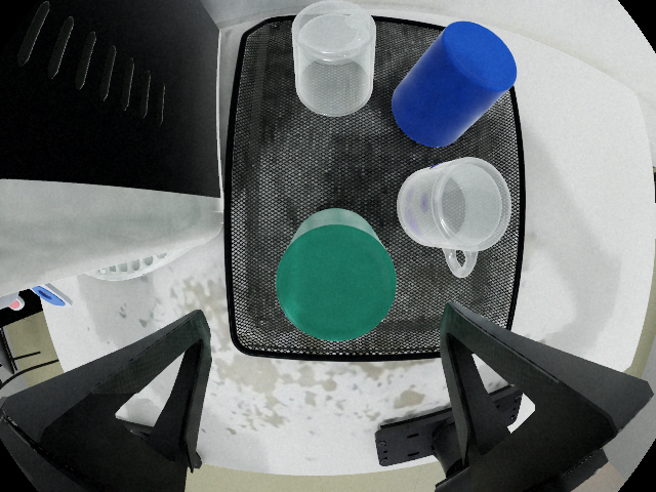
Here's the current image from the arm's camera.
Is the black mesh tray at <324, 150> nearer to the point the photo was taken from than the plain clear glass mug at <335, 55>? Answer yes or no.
no
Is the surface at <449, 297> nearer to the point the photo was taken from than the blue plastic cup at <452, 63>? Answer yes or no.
no
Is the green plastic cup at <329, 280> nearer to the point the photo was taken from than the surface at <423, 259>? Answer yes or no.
yes
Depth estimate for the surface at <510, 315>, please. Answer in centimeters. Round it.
approximately 21 centimeters
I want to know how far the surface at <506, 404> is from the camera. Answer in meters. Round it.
approximately 0.24 meters
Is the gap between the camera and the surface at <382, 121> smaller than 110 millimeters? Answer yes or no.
no
